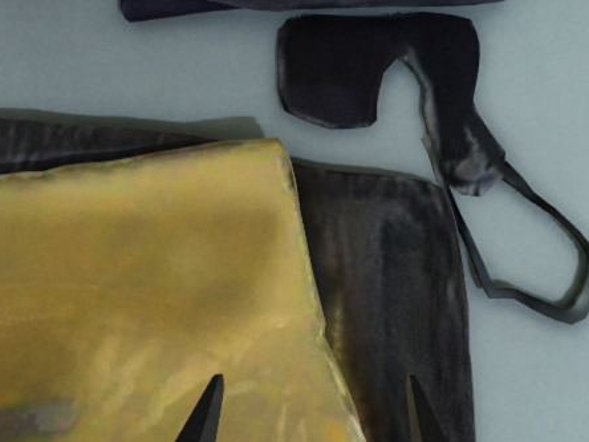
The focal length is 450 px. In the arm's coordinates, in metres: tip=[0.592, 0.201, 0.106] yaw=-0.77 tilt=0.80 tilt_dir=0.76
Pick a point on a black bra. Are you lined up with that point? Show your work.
Black bra: at (349, 71)
Going straight down, the gripper lands at: (316, 336)
Gap right in the picture ≈ 0.016 m
Gap up in the picture ≈ 0.126 m
Picture right, in the arm's axes = (cos(yaw), sin(yaw)) = (cos(-0.77), sin(-0.77)) = (0.718, -0.696)
Picture up, in the arm's axes = (-sin(yaw), cos(yaw)) = (0.696, 0.718)
Move = gap right × picture right + gap up × picture up = 0.016 × (0.718, -0.696) + 0.126 × (0.696, 0.718) = (0.099, 0.079) m
New position = tip + move = (0.592, 0.201) + (0.099, 0.079) = (0.691, 0.280) m
Length of the move = √(0.099² + 0.079²) = 0.127 m
Lined up (within 0.02 m)? 0.127 ≥ 0.02, so no
